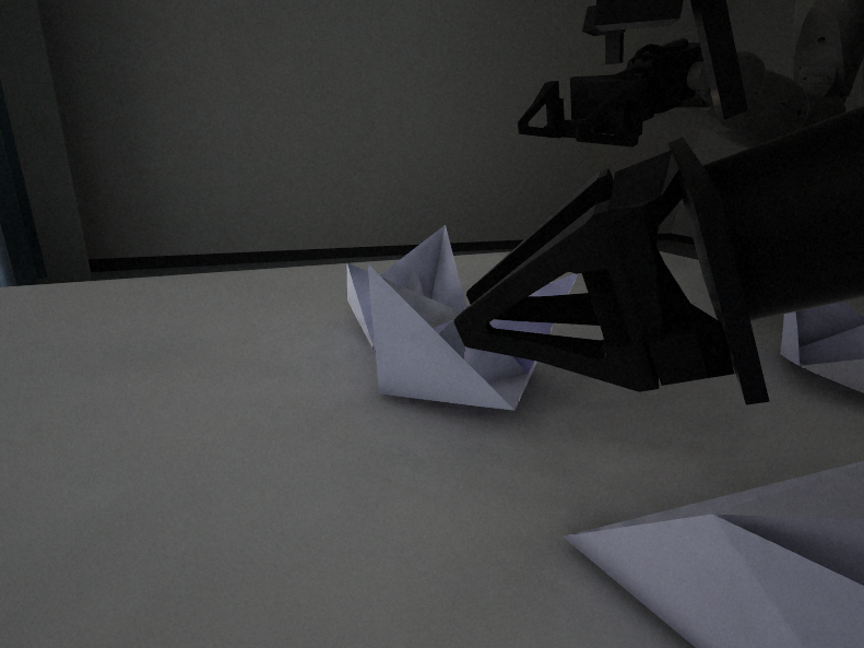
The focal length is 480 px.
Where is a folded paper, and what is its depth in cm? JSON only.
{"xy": [847, 334], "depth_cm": 34.3}
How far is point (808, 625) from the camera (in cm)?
11.1
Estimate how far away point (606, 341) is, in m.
0.174
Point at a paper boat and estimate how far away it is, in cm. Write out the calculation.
Location: (409, 374)
Opposite edges: (373, 328), (514, 409)
Size in the image = √((514 − 373)² + (409 − 328)²) = 163 px
True size ≈ 8.7 cm
Depth = focal length × true size / size in the image = 480 × 8.7 / 163 = 25.6 cm
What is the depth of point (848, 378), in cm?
31.0
